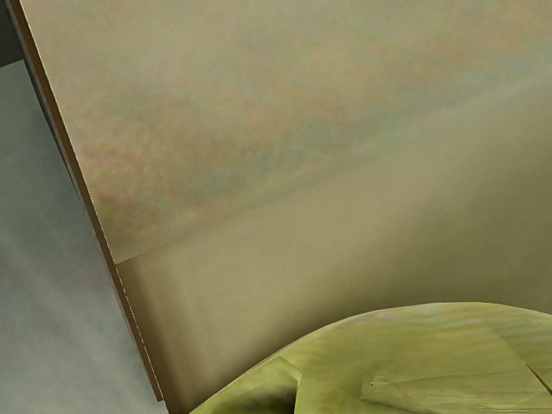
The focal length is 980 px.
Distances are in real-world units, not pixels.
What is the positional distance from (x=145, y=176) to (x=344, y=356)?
6.1 cm

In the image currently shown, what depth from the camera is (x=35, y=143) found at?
394mm

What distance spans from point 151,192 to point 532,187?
109 millimetres

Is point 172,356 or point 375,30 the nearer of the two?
point 375,30

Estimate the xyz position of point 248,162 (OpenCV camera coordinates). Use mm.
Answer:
(-7, -11, 236)

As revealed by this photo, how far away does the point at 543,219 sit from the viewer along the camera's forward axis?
28.2cm

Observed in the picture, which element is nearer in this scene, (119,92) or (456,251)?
(119,92)

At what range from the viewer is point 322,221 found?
0.830 ft

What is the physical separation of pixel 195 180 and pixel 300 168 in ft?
0.089

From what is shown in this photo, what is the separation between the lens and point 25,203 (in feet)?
1.226

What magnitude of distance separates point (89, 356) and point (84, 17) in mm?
156

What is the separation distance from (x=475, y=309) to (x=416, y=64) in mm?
60

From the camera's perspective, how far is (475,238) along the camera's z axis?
276mm

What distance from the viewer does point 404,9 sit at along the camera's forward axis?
0.231 m

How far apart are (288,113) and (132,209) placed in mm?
43

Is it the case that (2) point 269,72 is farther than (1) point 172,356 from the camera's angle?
No

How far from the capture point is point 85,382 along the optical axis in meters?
0.322

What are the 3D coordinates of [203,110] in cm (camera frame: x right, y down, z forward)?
(-1.7, -2.2, 22.4)

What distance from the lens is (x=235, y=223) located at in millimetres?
243

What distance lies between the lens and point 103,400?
317 millimetres

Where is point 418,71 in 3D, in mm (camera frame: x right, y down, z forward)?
(35, -33, 242)
